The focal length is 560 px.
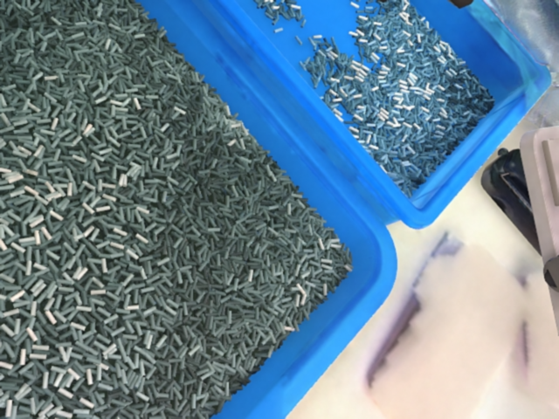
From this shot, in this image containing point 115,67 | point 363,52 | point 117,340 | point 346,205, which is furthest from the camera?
point 363,52

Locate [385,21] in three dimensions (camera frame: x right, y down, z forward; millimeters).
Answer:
(102, -182, 544)

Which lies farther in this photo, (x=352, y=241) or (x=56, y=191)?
(x=352, y=241)

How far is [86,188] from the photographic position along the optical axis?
364 millimetres

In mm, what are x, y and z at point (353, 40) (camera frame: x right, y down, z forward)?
(69, -157, 524)

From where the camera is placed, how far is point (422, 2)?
1.845ft

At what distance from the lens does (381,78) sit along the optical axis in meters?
0.516

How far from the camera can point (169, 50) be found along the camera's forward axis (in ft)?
1.406

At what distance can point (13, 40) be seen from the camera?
38.1 centimetres

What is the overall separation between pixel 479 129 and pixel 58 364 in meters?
0.402

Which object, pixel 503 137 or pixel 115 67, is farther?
pixel 503 137

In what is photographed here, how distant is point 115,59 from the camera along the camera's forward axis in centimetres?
40.2

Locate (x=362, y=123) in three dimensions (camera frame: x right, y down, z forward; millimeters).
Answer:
(72, -75, 489)

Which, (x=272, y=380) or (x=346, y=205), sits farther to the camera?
(x=346, y=205)

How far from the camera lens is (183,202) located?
38.4cm

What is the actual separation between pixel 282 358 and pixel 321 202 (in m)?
0.122

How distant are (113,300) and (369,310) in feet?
0.583

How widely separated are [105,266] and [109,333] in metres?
0.040

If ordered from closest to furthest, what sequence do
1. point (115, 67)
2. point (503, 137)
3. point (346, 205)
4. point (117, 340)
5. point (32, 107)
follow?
1. point (117, 340)
2. point (32, 107)
3. point (115, 67)
4. point (346, 205)
5. point (503, 137)

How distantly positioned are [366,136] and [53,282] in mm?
279

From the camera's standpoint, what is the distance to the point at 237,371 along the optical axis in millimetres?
374

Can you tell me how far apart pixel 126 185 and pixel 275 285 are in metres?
0.125

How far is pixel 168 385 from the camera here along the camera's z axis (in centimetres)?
35.2
